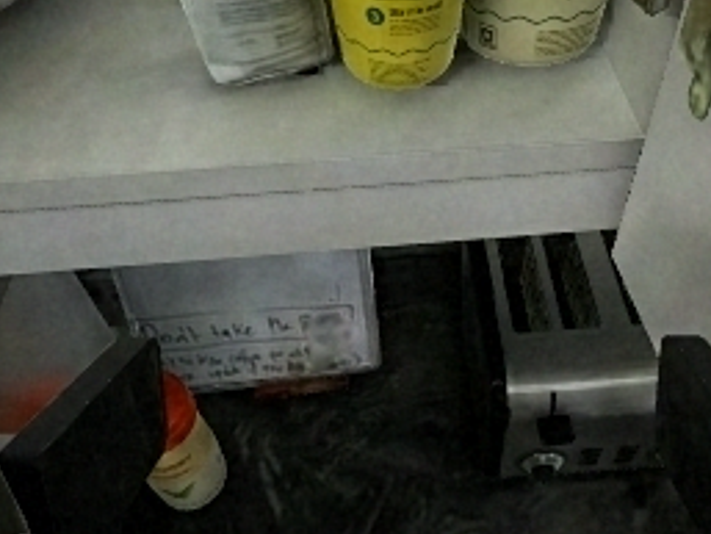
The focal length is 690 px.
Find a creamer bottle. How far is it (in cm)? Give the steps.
Position in the image: (197, 471)
Edges: (166, 503), (218, 440)
Apparent size = √((218 - 166)² + (503 - 440)²) = 82 px
True size ≈ 7.9 cm
Depth = focal length · true size / apparent size = 690 · 7.9 / 82 = 66.5 cm
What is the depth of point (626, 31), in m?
0.351
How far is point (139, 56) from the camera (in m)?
0.387
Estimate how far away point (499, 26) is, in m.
0.358
